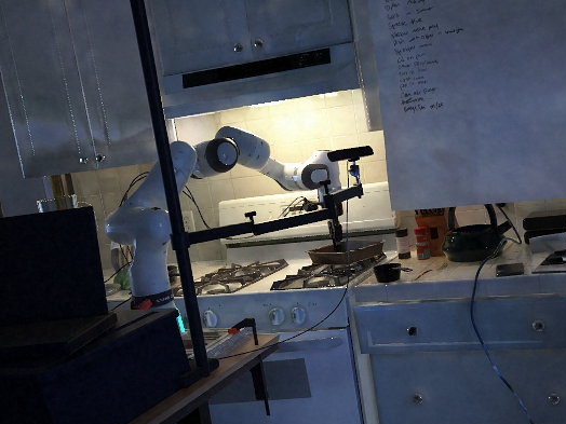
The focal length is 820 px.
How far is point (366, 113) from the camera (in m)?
2.74
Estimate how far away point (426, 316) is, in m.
2.44
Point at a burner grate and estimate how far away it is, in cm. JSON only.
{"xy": [229, 271], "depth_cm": 308.4}
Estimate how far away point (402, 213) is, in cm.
311.1
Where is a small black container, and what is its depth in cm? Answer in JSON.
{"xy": [387, 269], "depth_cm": 261.6}
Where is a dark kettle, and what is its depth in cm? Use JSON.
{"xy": [474, 249], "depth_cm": 261.6}
